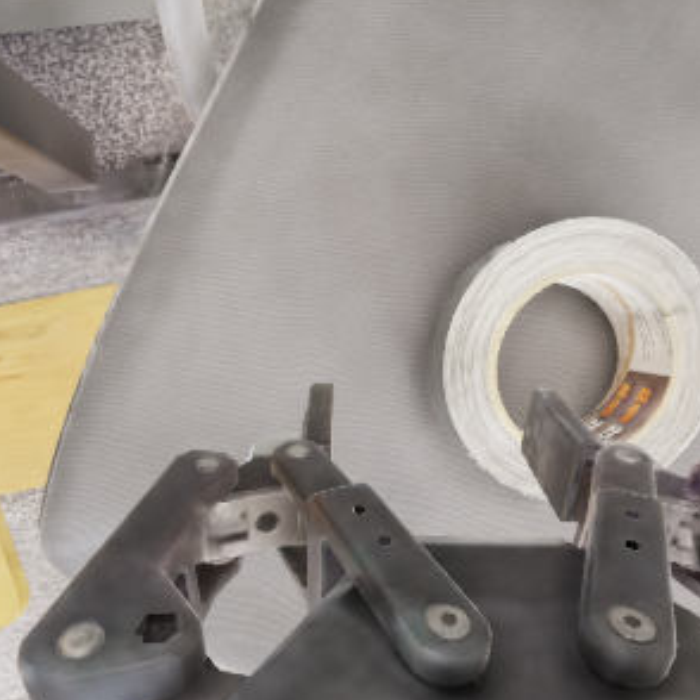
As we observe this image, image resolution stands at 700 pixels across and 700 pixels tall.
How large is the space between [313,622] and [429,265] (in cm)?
23.1

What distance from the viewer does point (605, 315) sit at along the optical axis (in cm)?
29.7

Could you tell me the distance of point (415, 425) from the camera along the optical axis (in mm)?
294

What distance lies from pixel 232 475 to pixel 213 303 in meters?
0.183

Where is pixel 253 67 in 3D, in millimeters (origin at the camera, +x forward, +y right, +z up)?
(286, -44, 123)

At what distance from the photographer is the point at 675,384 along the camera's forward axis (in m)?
0.248

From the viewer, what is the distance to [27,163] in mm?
788

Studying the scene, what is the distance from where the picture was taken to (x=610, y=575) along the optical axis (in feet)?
0.268

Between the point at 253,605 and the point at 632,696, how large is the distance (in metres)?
0.275

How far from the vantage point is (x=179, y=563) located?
9.5 cm

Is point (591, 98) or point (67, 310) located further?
point (67, 310)

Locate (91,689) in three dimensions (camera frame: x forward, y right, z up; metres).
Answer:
(0.068, -0.034, -0.044)

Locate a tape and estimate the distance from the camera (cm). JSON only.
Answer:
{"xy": [603, 260], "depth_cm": 24.6}

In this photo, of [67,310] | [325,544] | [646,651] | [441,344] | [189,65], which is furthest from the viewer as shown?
[67,310]

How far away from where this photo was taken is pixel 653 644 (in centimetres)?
6.9

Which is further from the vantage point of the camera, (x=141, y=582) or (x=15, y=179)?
(x=15, y=179)

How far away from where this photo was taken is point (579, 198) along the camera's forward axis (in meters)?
0.295
